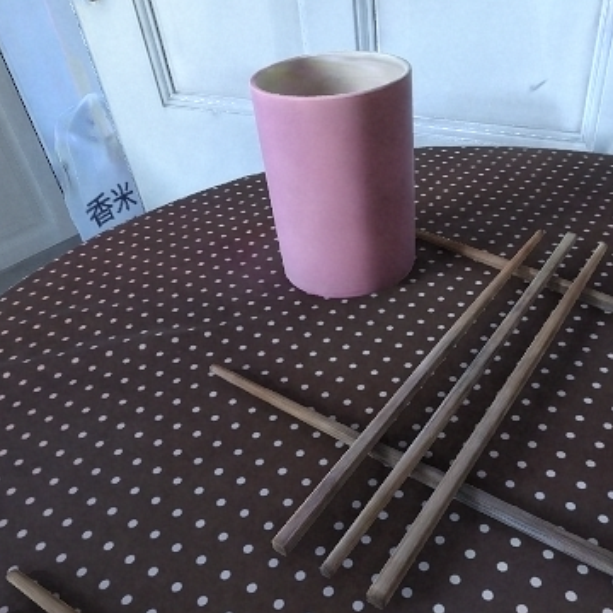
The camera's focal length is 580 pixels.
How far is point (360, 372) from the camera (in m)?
0.288
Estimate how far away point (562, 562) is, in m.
0.204
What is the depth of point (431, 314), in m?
0.320
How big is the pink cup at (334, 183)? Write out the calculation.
Physical size ≈ 13.6 cm
Edge pixels: (329, 51), (339, 297)
Size in the image = sqrt((339 - 329)^2 + (297 - 51)^2) = 246 px
